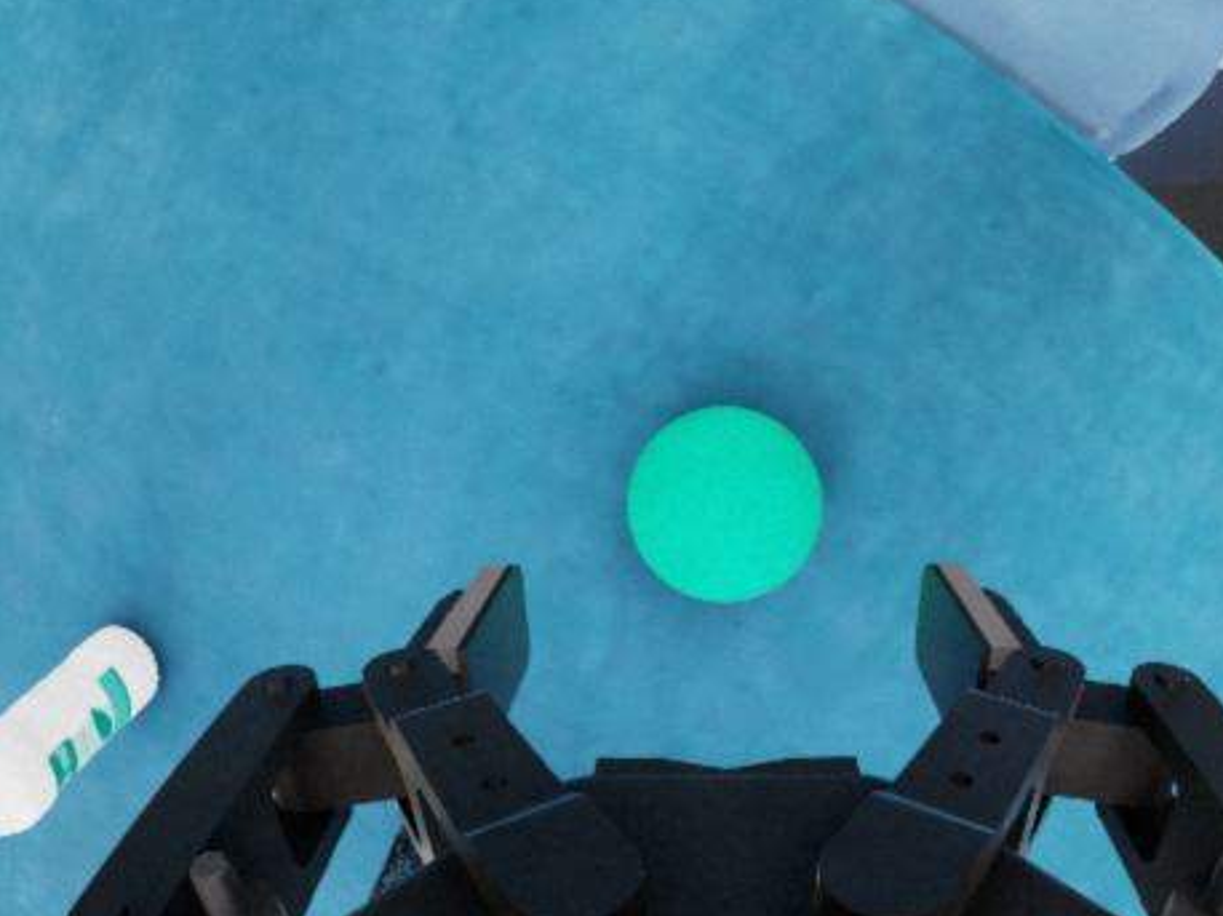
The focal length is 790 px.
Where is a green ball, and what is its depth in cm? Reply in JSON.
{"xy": [716, 500], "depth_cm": 19.5}
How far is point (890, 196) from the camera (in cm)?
21.2
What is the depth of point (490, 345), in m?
0.228
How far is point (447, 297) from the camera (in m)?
0.221
